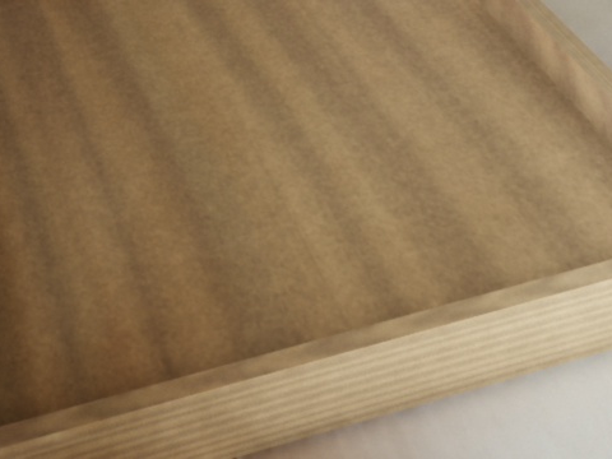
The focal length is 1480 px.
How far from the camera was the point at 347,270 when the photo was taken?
441 mm

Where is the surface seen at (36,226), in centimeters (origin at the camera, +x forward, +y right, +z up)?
(47.9, -8.7, 0.1)

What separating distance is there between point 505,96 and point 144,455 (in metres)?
0.202

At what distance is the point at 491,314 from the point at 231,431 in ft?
0.247

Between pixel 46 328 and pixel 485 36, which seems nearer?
pixel 46 328

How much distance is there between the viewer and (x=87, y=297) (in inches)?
17.49

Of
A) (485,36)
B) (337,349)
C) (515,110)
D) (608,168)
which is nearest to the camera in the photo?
(337,349)

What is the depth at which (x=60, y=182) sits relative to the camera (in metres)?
0.499

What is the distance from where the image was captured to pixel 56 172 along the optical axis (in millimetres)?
504

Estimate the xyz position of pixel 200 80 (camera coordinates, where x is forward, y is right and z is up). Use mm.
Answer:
(546, -39, 55)

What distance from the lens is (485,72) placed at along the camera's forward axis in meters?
0.530

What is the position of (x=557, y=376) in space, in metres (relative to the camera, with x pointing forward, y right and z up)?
(0.405, 0.069, -0.040)

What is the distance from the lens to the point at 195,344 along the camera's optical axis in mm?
420

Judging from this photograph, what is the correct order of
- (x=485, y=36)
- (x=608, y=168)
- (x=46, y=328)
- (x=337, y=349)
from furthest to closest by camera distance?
1. (x=485, y=36)
2. (x=608, y=168)
3. (x=46, y=328)
4. (x=337, y=349)

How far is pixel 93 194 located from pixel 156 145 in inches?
1.30

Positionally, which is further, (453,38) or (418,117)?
(453,38)

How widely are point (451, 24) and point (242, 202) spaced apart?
0.435 ft

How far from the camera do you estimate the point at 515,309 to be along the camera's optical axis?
393 mm

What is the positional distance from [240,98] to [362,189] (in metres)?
0.078

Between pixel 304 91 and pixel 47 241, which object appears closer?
pixel 47 241

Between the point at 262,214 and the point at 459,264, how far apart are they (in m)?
0.070

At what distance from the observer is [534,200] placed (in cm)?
46.1

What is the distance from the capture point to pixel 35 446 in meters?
0.371
